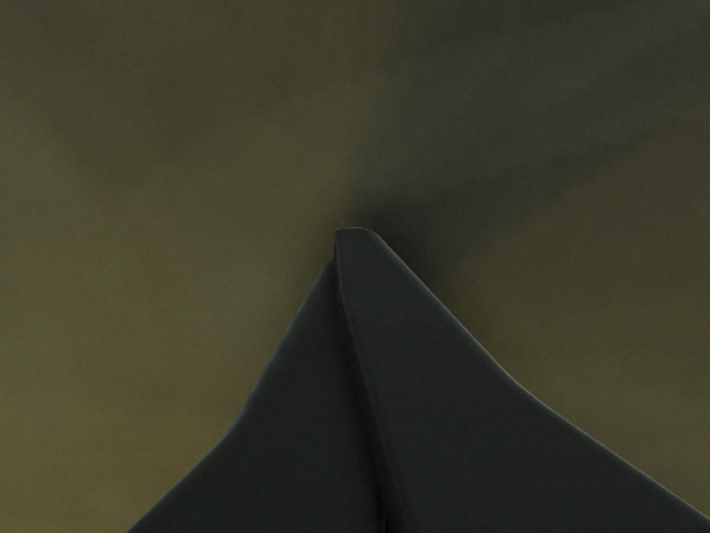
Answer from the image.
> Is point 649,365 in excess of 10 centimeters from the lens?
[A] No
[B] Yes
A
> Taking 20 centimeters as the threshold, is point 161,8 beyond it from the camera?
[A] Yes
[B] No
B
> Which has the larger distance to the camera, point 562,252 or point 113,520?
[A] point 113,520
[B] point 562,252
A
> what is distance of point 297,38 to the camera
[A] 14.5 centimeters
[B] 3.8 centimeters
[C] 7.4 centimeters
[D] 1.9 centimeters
C
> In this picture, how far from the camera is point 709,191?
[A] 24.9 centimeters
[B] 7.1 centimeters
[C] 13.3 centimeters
B
